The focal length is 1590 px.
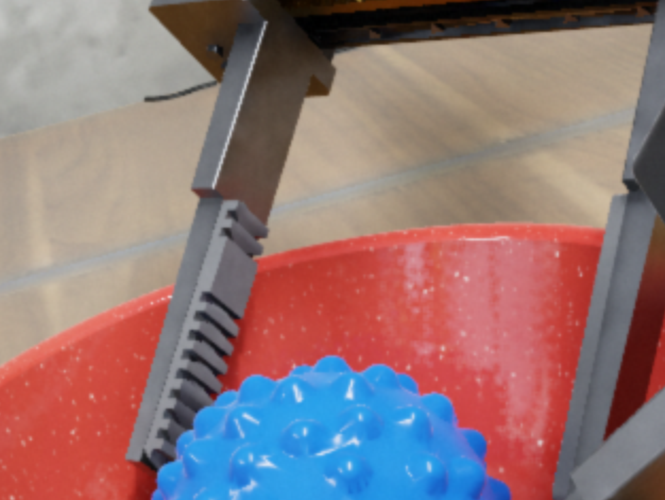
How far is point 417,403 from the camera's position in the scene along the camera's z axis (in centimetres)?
26.4

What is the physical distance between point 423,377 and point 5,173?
1.306ft

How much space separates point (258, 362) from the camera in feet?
1.082

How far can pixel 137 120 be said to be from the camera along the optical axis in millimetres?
728

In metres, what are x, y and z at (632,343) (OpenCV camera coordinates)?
(0.048, 0.015, 0.257)

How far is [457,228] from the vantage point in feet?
1.068

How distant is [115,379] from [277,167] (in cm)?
5.5

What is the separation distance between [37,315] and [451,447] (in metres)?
0.270

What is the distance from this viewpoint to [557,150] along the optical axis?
55.3cm

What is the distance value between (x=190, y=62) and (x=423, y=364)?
46.3 centimetres

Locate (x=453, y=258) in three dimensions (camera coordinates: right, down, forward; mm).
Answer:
(25, 2, 324)

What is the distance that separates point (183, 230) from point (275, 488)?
12.42 inches

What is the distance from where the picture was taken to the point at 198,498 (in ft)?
0.817

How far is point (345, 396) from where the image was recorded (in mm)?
257

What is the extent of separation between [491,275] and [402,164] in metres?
0.257

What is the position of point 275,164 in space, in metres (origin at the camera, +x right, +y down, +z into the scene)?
(-0.012, -0.018, 0.329)

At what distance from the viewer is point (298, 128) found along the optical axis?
653 mm

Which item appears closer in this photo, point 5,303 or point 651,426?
point 651,426

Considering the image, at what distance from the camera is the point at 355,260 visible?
33.0cm

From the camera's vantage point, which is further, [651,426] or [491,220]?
[491,220]
